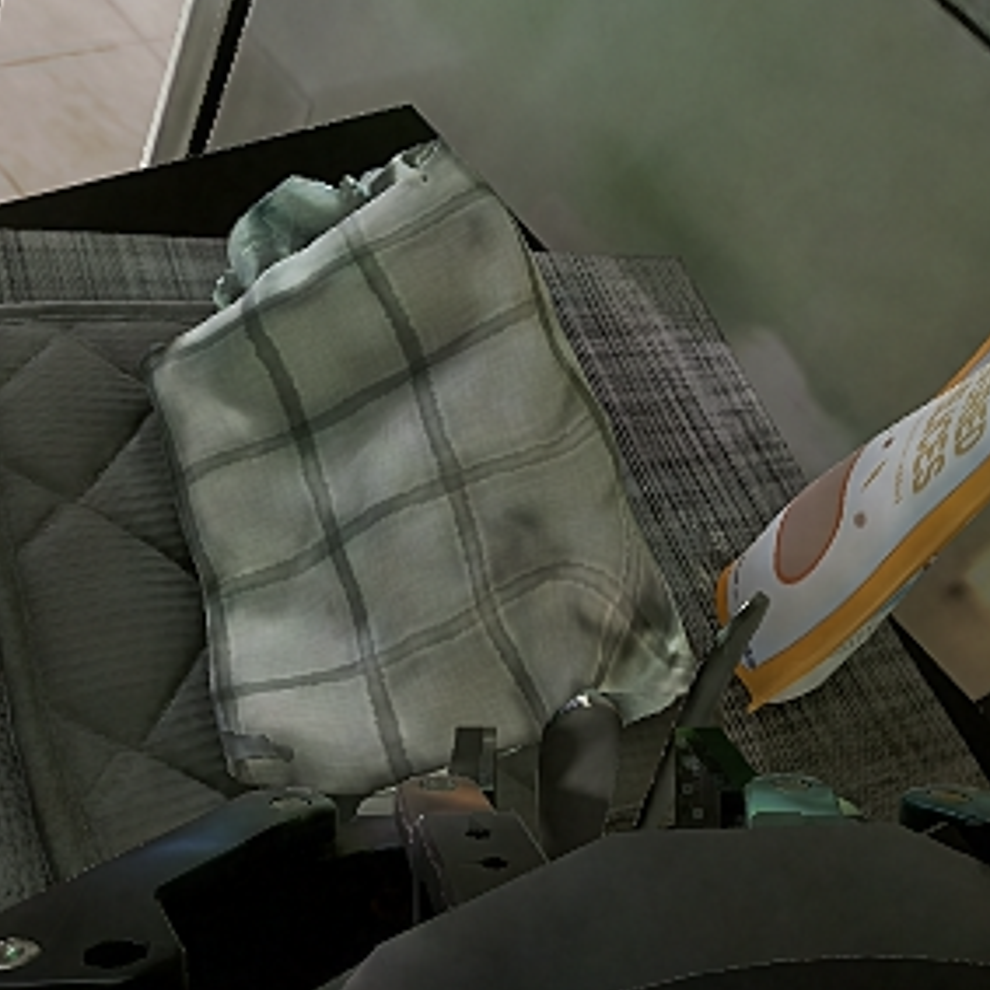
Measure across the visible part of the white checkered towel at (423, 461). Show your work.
True span ≈ 12.2 cm
Edges: (182, 530), (605, 409)
Span in pixels = sqrt((605 - 182)^2 + (530 - 409)^2) = 440 px
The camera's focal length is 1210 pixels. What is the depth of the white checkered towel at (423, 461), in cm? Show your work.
Depth = focal length * true span / span in pixels = 1210 * 12.2 / 440 = 33.5 cm
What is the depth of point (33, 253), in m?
0.399
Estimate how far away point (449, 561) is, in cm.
31.4
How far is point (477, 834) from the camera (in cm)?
12.9
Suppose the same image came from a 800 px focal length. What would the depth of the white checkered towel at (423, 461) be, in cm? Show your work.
Depth = focal length * true span / span in pixels = 800 * 12.2 / 440 = 22.2 cm
